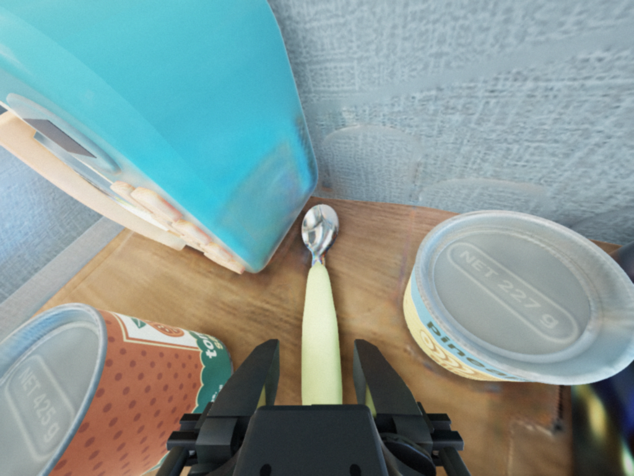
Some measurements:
(1) Estimate the distance from the camera to the green-handled spoon near <317, 346>. Use cm.
Solution: 12 centimeters
(2) So how far is pixel <26, 446> from the green-handled spoon near <317, 346>? Use cm.
Solution: 11 centimeters
(3) Pixel <474, 454> or pixel <26, 446>, farther from camera?
Solution: pixel <474, 454>
(4) Kindly provide the distance between pixel <25, 396> and pixel <295, 109>. Use cm.
Solution: 17 centimeters
(5) which is nearer, pixel <496, 186> or pixel <131, 127>
Solution: pixel <131, 127>
